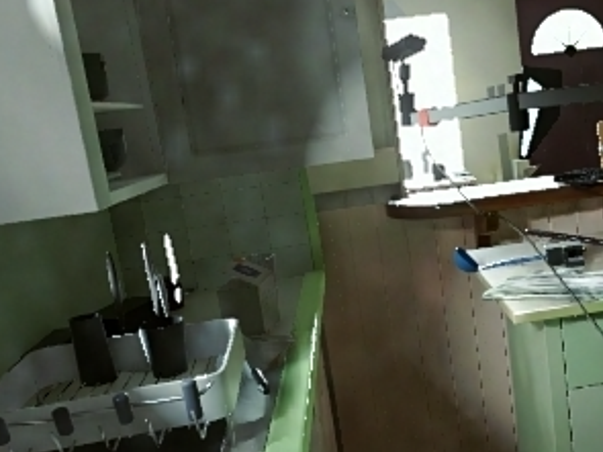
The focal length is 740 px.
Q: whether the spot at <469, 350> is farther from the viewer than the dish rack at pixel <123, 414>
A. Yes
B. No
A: A
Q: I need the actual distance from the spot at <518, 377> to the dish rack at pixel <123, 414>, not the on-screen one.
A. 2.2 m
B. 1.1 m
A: B
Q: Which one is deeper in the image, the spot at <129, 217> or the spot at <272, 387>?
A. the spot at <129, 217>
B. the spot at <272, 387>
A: A
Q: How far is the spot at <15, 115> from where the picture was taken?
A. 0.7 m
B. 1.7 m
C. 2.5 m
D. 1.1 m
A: D
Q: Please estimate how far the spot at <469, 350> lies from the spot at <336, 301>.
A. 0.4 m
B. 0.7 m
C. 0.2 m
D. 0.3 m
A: A
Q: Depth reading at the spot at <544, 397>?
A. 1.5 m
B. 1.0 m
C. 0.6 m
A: A
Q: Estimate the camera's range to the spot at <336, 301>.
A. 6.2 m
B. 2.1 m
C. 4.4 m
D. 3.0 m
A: B
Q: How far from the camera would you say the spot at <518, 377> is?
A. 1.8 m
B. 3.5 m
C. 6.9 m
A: A
